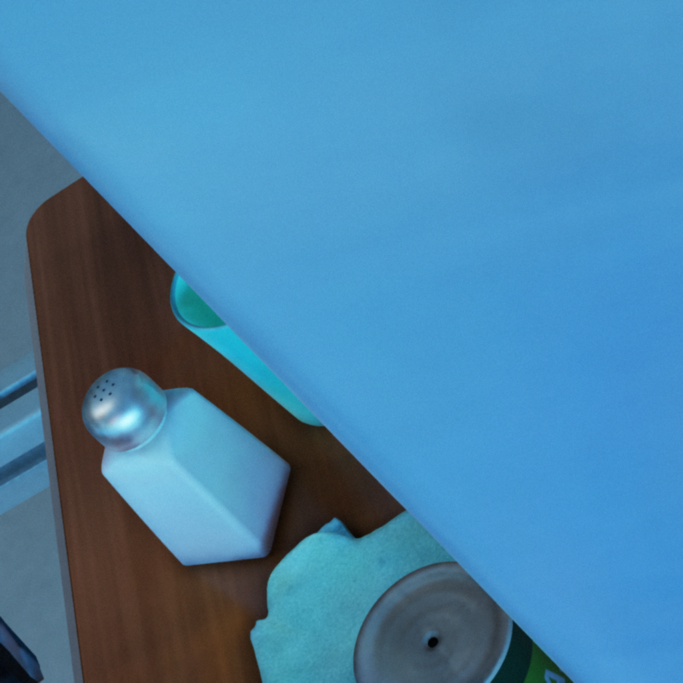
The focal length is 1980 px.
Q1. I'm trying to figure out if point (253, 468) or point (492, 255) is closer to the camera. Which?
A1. Point (492, 255)

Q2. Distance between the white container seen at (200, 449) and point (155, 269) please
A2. 154 millimeters

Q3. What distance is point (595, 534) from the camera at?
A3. 386 millimeters

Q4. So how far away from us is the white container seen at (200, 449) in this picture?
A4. 620 millimeters

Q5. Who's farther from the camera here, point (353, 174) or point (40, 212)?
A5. Point (40, 212)

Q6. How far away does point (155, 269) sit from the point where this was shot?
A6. 759 millimeters

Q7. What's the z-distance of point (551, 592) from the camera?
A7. 396 millimeters

